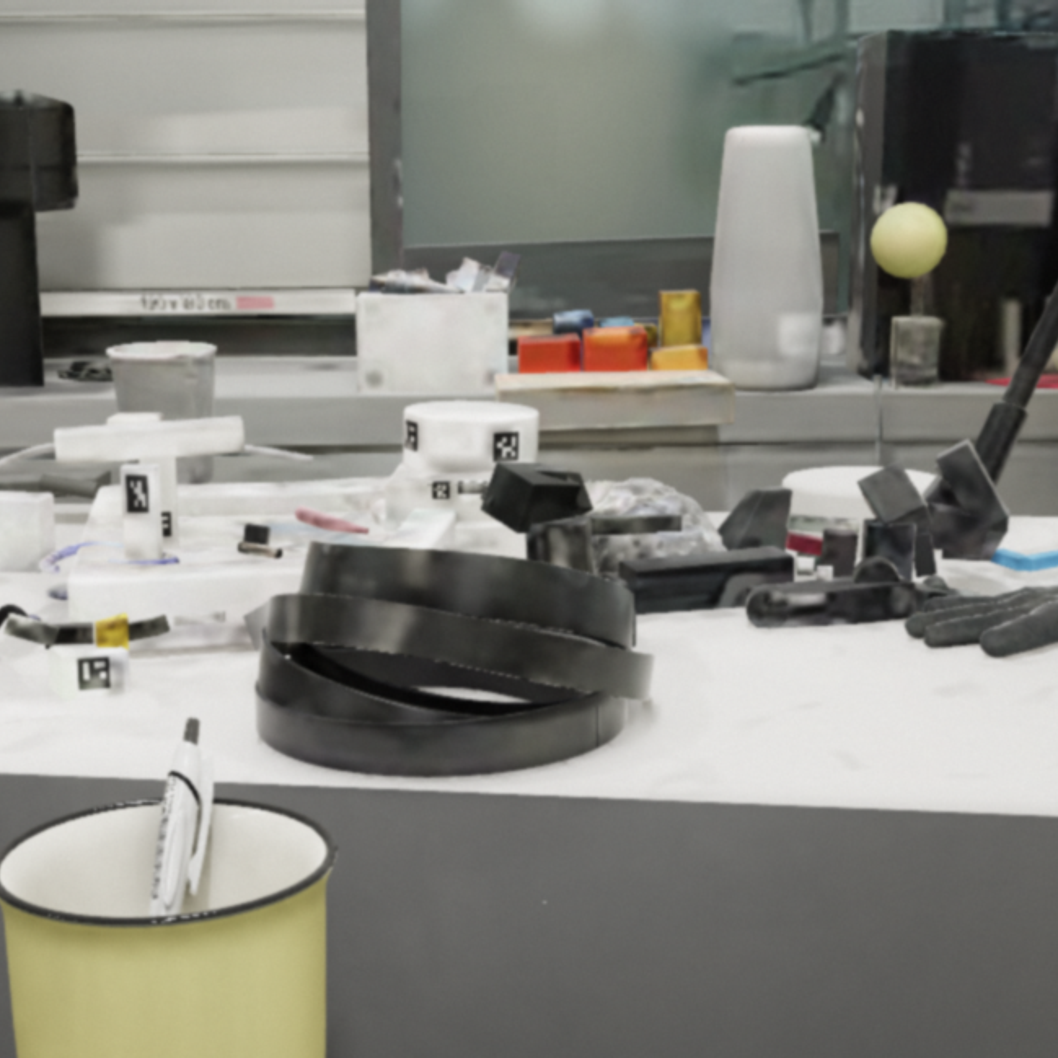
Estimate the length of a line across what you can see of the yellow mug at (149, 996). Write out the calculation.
Physical size ≈ 8.5 cm
Endpoints: (11, 996), (325, 996)
Apparent size = 325 - 11 = 314 px
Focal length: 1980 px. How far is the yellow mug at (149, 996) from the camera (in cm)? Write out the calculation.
Depth = focal length · physical size / apparent size = 1980 · 8.5 / 314 = 53.6 cm
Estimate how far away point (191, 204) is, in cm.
228.2
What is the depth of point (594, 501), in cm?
146.3
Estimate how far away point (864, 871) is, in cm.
78.7
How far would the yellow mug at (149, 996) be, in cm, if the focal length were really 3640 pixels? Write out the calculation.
Depth = focal length · physical size / apparent size = 3640 · 8.5 / 314 = 98.5 cm
